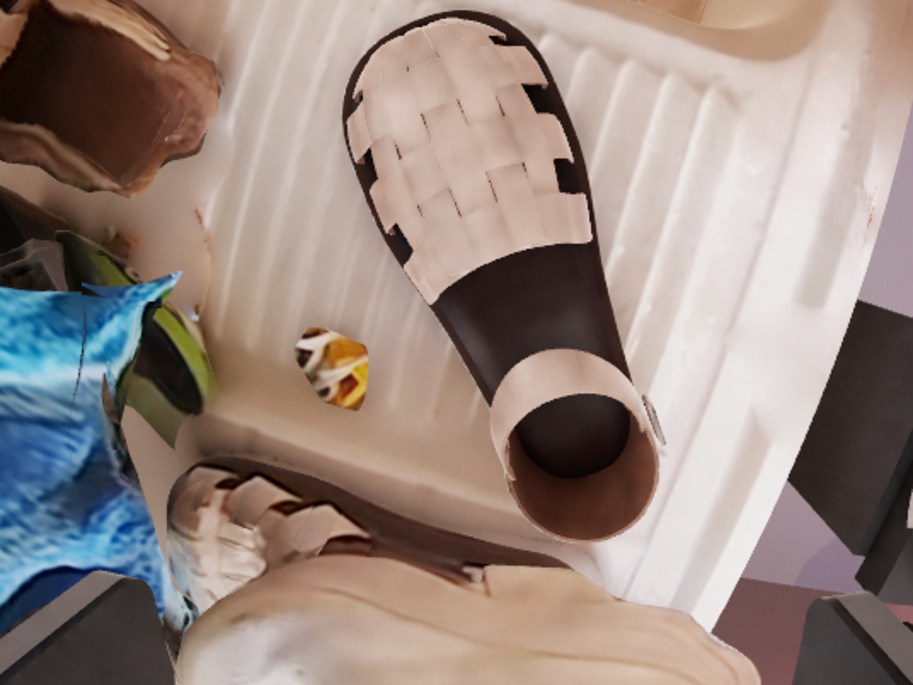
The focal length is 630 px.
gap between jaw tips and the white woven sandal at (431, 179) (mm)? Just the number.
185
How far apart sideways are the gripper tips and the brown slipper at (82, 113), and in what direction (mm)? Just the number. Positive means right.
-196
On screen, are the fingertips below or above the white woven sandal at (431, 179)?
below
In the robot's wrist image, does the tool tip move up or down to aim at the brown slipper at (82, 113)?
up
